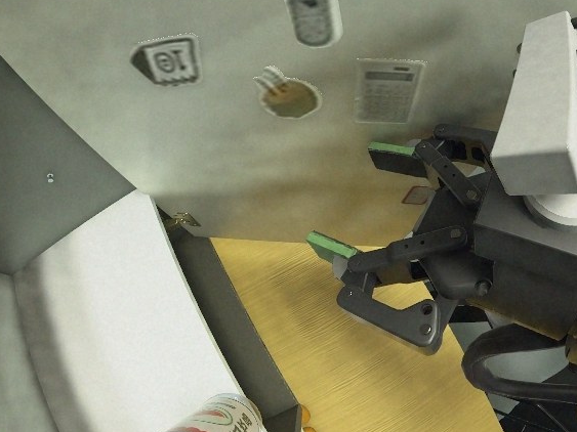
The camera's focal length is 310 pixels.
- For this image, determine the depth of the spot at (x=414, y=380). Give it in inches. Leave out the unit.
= 21.8
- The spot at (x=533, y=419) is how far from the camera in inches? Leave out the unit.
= 33.8
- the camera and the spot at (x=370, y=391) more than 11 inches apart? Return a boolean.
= true
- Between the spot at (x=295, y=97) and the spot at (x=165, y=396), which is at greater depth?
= spot at (x=165, y=396)
